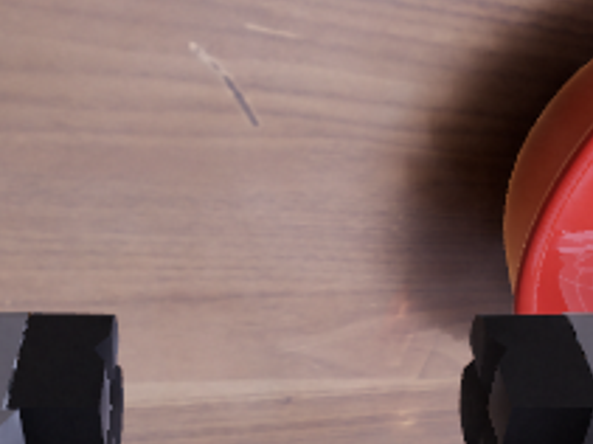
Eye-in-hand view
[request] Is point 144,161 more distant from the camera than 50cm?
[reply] No
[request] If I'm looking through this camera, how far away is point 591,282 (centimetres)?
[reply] 41.6cm
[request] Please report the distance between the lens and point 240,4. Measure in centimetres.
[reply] 28.9cm
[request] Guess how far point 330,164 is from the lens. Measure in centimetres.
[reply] 33.7cm
